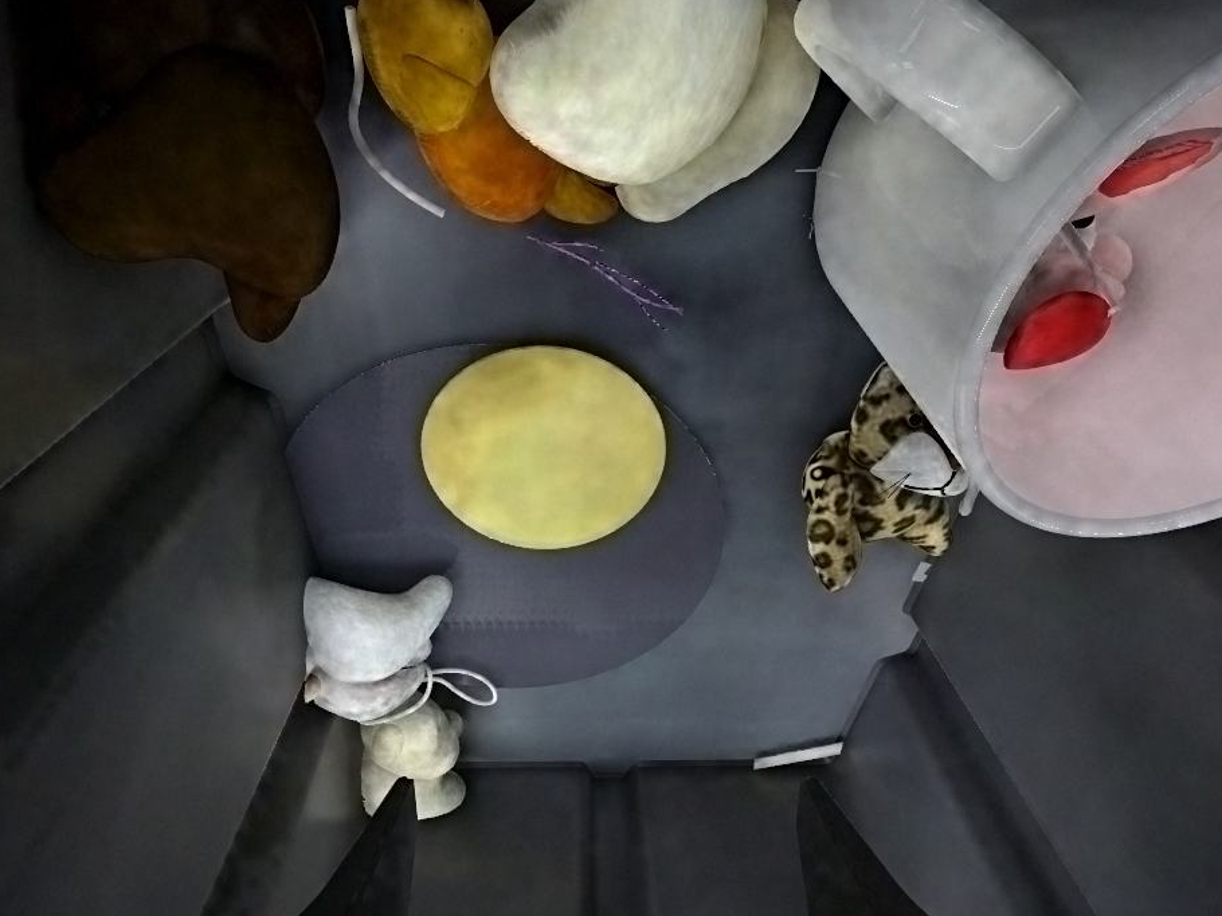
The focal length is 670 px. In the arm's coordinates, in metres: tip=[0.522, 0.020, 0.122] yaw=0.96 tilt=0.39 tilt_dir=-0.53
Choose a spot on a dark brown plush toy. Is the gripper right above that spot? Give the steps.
Dark brown plush toy: at (130, 190)
Where the gripper would land: (588, 483)
Error right in the picture ≈ -0.073 m
Error up in the picture ≈ 0.098 m
Picture right, in the arm's axes = (cos(yaw), sin(yaw)) = (cos(0.96), sin(0.96)) = (0.574, 0.819)
Picture up, in the arm's axes = (-sin(yaw), cos(yaw)) = (-0.819, 0.574)
Move = error right × picture right + error up × picture up = -0.073 × (0.574, 0.819) + 0.098 × (-0.819, 0.574) = (-0.122, -0.004) m
Target = tip + move = (0.522, 0.020) + (-0.122, -0.004) = (0.400, 0.016) m
Length of the move = √((-0.122)² + (-0.004)²) = 0.122 m
Lined up (within 0.02 m)? 0.122 ≥ 0.02, so no
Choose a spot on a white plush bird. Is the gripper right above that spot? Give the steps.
White plush bird: at (363, 657)
Where the gripper would land: (588, 483)
Error right in the picture ≈ -0.074 m
Error up in the picture ≈ -0.047 m
Picture right, in the arm's axes = (cos(yaw), sin(yaw)) = (cos(0.96), sin(0.96)) = (0.574, 0.819)
Picture up, in the arm's axes = (-sin(yaw), cos(yaw)) = (-0.819, 0.574)
Move = error right × picture right + error up × picture up = -0.074 × (0.574, 0.819) + (-0.047) × (-0.819, 0.574) = (-0.004, -0.088) m
Target = tip + move = (0.522, 0.020) + (-0.004, -0.088) = (0.518, -0.068) m
Length of the move = √((-0.004)² + (-0.088)²) = 0.088 m
Lined up (within 0.02 m)? 0.088 ≥ 0.02, so no
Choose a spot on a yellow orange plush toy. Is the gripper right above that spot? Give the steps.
Yellow orange plush toy: at (406, 49)
Where the gripper would land: (588, 483)
Error right in the picture ≈ -0.030 m
Error up in the picture ≈ 0.114 m
Picture right, in the arm's axes = (cos(yaw), sin(yaw)) = (cos(0.96), sin(0.96)) = (0.574, 0.819)
Picture up, in the arm's axes = (-sin(yaw), cos(yaw)) = (-0.819, 0.574)
Move = error right × picture right + error up × picture up = -0.030 × (0.574, 0.819) + 0.114 × (-0.819, 0.574) = (-0.111, 0.041) m
Target = tip + move = (0.522, 0.020) + (-0.111, 0.041) = (0.411, 0.061) m
Length of the move = √((-0.111)² + 0.041²) = 0.118 m
Lined up (within 0.02 m)? 0.118 ≥ 0.02, so no
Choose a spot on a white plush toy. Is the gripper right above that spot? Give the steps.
White plush toy: at (630, 23)
Where the gripper would land: (588, 483)
Error right in the picture ≈ 0.005 m
Error up in the picture ≈ 0.116 m
Picture right, in the arm's axes = (cos(yaw), sin(yaw)) = (cos(0.96), sin(0.96)) = (0.574, 0.819)
Picture up, in the arm's axes = (-sin(yaw), cos(yaw)) = (-0.819, 0.574)
Move = error right × picture right + error up × picture up = 0.005 × (0.574, 0.819) + 0.116 × (-0.819, 0.574) = (-0.092, 0.071) m
Target = tip + move = (0.522, 0.020) + (-0.092, 0.071) = (0.430, 0.091) m
Length of the move = √((-0.092)² + 0.071²) = 0.116 m
Lined up (within 0.02 m)? 0.116 ≥ 0.02, so no
